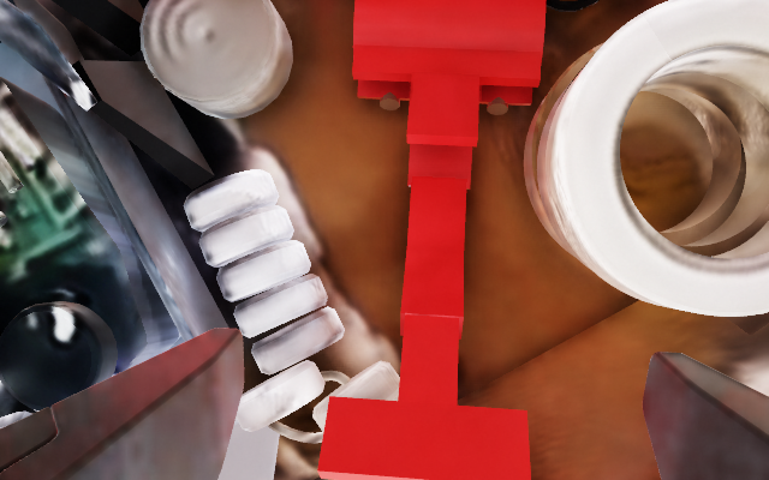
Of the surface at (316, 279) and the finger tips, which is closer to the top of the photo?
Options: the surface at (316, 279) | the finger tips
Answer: the surface at (316, 279)
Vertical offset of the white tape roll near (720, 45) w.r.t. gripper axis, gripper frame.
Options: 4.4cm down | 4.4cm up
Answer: 4.4cm up
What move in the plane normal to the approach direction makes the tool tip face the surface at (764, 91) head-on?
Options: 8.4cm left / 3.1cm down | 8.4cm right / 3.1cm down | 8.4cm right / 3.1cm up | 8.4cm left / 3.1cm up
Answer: 8.4cm right / 3.1cm up
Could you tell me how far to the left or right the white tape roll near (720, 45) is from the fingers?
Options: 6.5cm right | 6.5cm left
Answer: 6.5cm right
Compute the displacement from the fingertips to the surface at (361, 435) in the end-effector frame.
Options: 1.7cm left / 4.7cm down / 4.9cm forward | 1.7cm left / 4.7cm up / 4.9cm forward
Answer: 1.7cm left / 4.7cm down / 4.9cm forward
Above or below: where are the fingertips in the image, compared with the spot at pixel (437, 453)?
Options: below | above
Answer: above
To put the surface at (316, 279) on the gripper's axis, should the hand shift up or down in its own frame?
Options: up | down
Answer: down
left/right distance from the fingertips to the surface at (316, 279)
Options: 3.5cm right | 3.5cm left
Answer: 3.5cm left
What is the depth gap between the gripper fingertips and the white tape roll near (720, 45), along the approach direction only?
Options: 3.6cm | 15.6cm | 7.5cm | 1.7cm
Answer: 7.5cm
